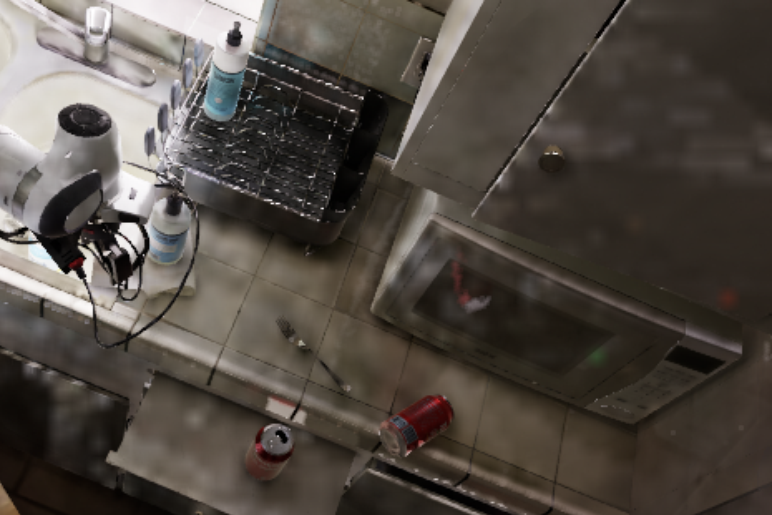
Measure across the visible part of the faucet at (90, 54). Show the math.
True span ≈ 25.3 cm
Edge pixels: (36, 32), (155, 82)
Span in the image = √((155 - 36)² + (82 - 32)²) = 129 px
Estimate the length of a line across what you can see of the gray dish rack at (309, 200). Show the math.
True span ≈ 38.8 cm
Edge pixels: (171, 93), (363, 185)
Span in the image = √((363 - 171)² + (185 - 93)²) = 213 px
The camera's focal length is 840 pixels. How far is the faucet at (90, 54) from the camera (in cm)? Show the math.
Distance = focal length × true span / span in the image = 840 × 25.3 / 129 = 164.7 cm
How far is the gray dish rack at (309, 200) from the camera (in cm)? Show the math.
Distance = focal length × true span / span in the image = 840 × 38.8 / 213 = 153.0 cm
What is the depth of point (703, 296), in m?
1.201
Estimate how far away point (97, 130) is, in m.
1.092
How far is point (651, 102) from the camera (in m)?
0.951
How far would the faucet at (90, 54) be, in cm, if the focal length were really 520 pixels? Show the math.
Distance = focal length × true span / span in the image = 520 × 25.3 / 129 = 102.0 cm
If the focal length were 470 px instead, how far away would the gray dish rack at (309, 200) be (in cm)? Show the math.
Distance = focal length × true span / span in the image = 470 × 38.8 / 213 = 85.6 cm
